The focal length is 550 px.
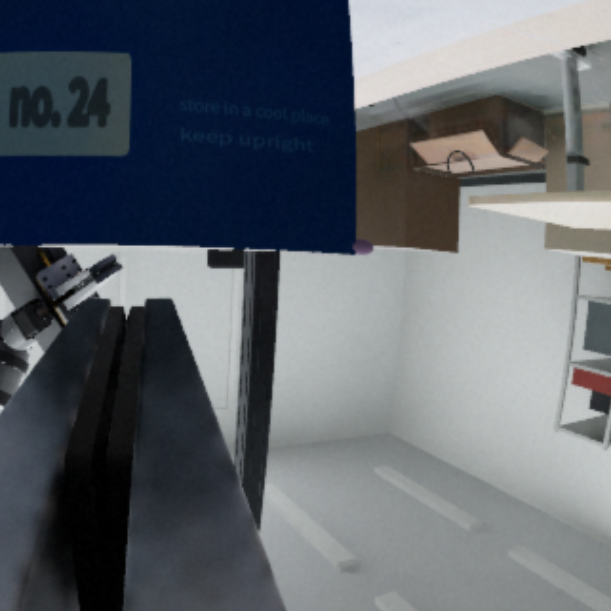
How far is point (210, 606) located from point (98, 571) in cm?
1.9

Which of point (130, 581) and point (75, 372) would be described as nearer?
point (130, 581)

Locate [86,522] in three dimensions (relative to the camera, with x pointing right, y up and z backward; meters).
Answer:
(-0.015, -0.016, -0.035)

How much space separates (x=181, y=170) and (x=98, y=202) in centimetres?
2.0

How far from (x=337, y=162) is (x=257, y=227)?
0.03 metres

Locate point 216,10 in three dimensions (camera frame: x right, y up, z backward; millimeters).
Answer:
(-17, 69, -114)

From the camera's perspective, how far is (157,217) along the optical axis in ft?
0.38

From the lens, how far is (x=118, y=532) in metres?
0.04

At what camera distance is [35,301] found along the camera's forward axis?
41.5 centimetres

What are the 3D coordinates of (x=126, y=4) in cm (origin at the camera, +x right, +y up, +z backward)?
(-3.6, 6.9, -10.6)

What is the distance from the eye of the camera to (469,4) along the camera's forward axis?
30.9 centimetres

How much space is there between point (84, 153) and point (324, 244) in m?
0.06

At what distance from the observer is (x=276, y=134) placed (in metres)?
0.12

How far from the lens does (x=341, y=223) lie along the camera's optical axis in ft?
0.43

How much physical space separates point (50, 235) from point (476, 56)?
42.3 centimetres

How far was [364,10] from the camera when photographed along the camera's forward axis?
0.33 m

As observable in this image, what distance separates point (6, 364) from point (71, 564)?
61.8 centimetres

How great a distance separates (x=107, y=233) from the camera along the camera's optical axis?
0.11 m

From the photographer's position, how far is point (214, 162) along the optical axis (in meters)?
0.12
